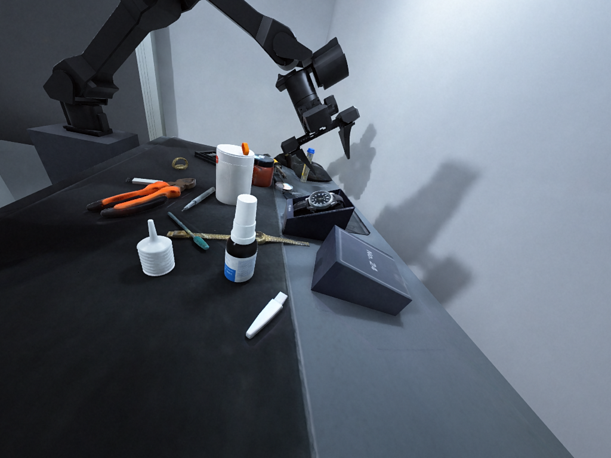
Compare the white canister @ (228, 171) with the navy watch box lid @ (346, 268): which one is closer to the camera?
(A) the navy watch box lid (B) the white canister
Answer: A
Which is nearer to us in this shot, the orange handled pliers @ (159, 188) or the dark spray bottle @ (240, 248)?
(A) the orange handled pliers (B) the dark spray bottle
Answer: B
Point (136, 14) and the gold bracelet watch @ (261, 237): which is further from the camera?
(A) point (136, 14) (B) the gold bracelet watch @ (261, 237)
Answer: A
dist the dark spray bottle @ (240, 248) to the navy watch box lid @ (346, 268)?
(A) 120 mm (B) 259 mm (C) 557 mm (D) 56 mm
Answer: A
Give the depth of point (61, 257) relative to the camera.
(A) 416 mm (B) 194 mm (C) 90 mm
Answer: B
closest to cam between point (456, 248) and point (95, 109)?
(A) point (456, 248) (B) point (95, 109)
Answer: A
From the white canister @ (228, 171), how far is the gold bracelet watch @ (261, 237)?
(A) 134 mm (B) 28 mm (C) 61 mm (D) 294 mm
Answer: A
